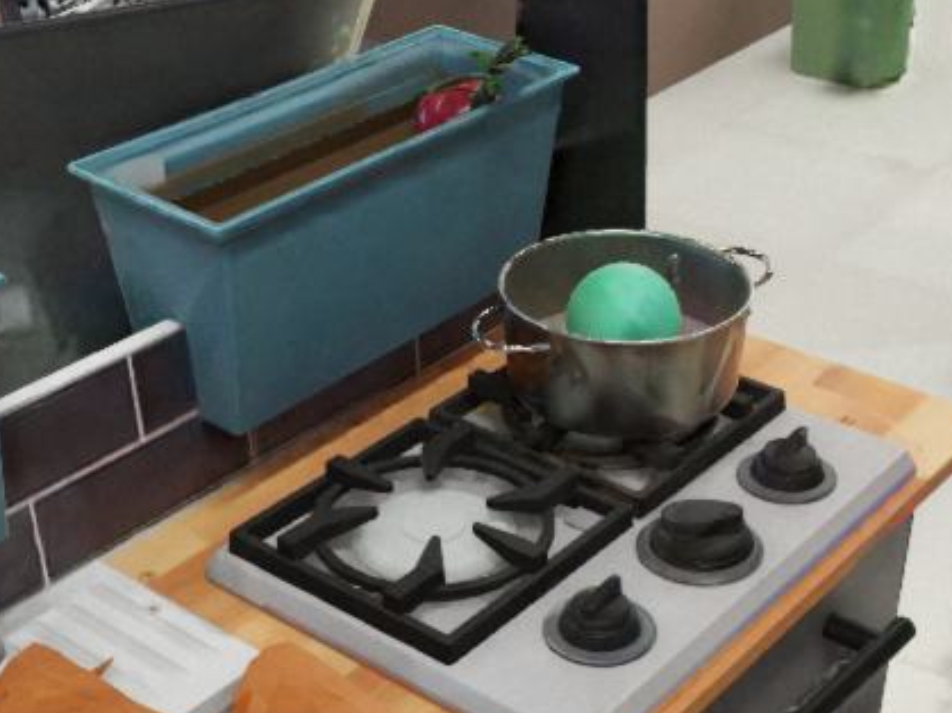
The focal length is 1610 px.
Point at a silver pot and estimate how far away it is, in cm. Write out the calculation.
Pixel: (703, 378)
Edge pixels: (490, 306), (742, 356)
Apparent size = sqrt((742 - 490)**2 + (356 - 306)**2) = 257 px
True size ~ 12.7 cm
Depth = focal length * true size / apparent size = 1610 * 12.7 / 257 = 79.6 cm
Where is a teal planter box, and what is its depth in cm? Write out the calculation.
Pixel: (221, 207)
Edge pixels: (305, 75), (412, 338)
Apparent size = sqrt((412 - 305)**2 + (338 - 75)**2) = 284 px
True size ~ 14.6 cm
Depth = focal length * true size / apparent size = 1610 * 14.6 / 284 = 82.8 cm
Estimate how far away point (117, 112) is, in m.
0.78
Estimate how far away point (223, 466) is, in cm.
82.1
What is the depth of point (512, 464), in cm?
80.2
